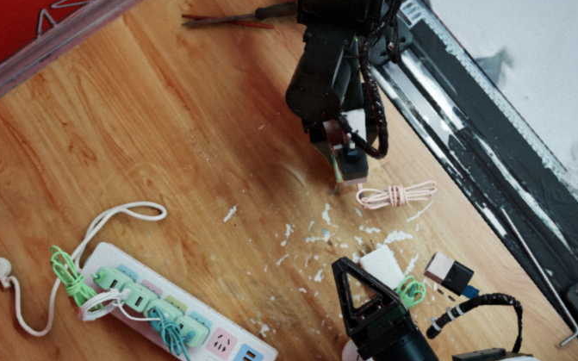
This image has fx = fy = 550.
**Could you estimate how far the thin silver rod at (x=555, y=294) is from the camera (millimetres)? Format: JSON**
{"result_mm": 735}

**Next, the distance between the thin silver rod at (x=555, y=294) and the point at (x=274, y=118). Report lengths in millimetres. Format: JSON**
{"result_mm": 466}

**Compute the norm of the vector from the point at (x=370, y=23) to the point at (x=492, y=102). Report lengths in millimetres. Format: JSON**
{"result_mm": 309}

